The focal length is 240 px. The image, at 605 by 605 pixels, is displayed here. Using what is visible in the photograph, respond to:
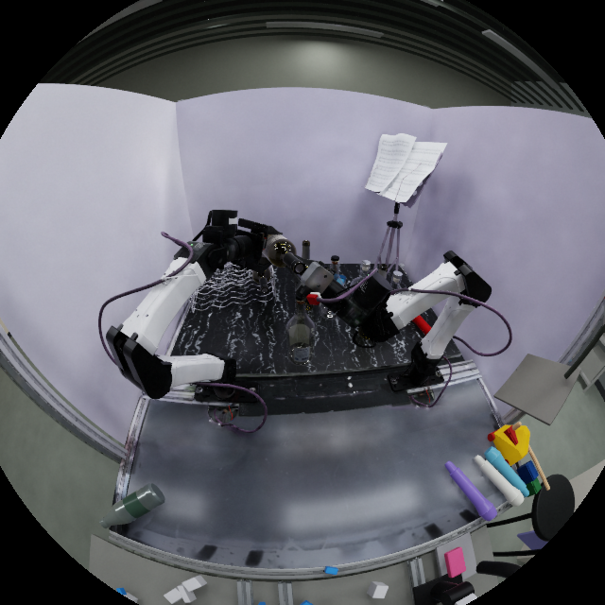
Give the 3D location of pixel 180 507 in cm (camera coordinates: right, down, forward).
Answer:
(-30.0, 50.1, 36.9)

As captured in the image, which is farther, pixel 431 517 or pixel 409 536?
pixel 431 517

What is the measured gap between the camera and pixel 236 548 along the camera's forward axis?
1.009ft

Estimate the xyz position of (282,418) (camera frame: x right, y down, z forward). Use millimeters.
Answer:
(-56, 321, 602)

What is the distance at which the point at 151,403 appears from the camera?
0.598 metres

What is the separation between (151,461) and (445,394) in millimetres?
910

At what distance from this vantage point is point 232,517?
14.65 inches

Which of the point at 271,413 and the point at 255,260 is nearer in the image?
the point at 255,260

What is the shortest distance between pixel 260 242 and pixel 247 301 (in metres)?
0.501

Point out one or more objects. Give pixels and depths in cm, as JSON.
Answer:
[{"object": "clear bottle", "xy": [302, 351], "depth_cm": 69.8}, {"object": "printed paper sheets", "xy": [428, 153], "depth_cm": 67.4}, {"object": "dark wine bottle", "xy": [277, 254], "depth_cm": 55.9}, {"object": "pale purple tripod stand", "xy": [400, 224], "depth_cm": 94.7}]

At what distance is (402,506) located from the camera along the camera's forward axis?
1.269ft

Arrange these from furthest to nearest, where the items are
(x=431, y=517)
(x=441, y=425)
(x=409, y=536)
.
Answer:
(x=441, y=425) → (x=431, y=517) → (x=409, y=536)

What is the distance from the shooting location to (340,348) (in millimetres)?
812

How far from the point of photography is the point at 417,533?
0.319 meters

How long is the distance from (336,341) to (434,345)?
1.202 ft

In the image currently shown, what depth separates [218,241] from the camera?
1.478 feet

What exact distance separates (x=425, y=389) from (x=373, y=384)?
7.09 inches

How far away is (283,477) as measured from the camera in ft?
1.531
